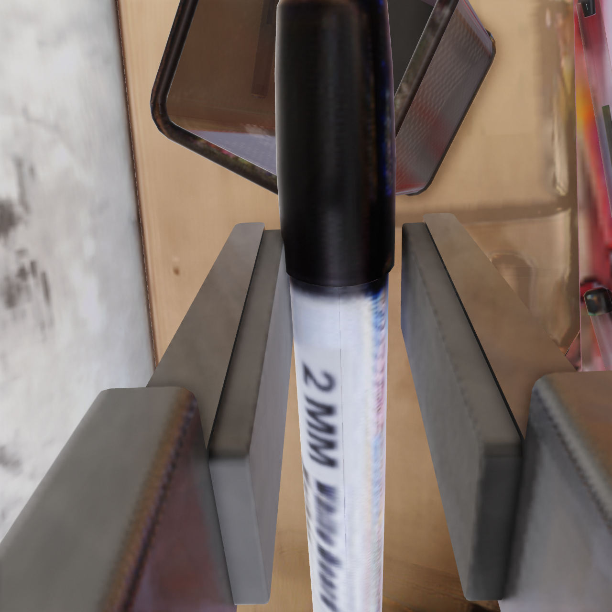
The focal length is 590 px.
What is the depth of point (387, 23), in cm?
6.8
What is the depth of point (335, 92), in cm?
6.7
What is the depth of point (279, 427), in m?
0.066
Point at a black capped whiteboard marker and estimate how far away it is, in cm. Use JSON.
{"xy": [336, 366], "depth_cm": 8.6}
